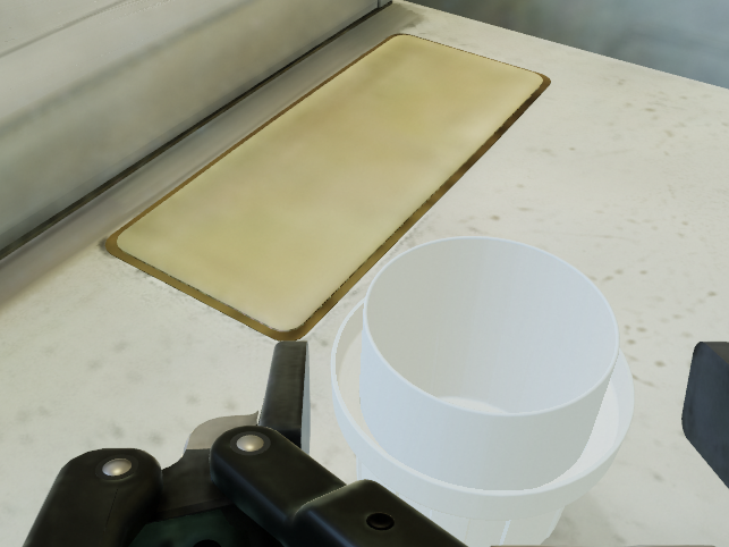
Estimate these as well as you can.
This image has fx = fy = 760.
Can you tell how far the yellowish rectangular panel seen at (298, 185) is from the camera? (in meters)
Somewhere near 0.317 m.

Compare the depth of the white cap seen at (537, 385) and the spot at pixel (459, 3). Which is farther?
My answer is the spot at pixel (459, 3).

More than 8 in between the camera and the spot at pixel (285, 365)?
No.

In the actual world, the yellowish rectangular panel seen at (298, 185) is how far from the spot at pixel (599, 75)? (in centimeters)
Roughly 18.5 cm.

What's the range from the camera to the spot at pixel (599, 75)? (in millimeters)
Approximately 403 mm.

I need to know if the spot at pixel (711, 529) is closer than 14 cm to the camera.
No.

